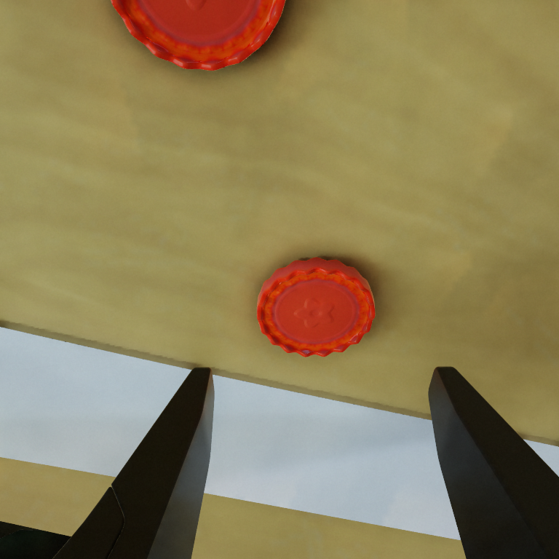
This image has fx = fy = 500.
How far off is the red disc at (304, 325) from the point at (92, 481)?
(A) 0.06 m (B) 0.09 m (C) 0.12 m
C
is the red disc at (304, 325) closer than 0.3 m to the camera
(A) No (B) Yes
B
Please tell me whether the point at (92, 481) or the point at (195, 34) is farther from the camera.
(A) the point at (195, 34) (B) the point at (92, 481)
B
How far back from the lens is the point at (46, 278)?
(A) 0.14 m (B) 0.08 m (C) 0.05 m
A
How far back from the lens is the point at (7, 375)?
(A) 0.16 m (B) 0.25 m
A
Which is more close to camera, the point at (482, 327) or the point at (70, 413)?
(A) the point at (70, 413) (B) the point at (482, 327)
B
What is the depth value of the point at (276, 303)?
(A) 0.07 m (B) 0.13 m
B
Estimate the distance that separates the point at (46, 278) and the point at (7, 375).
(A) 0.04 m (B) 0.02 m (C) 0.01 m
A
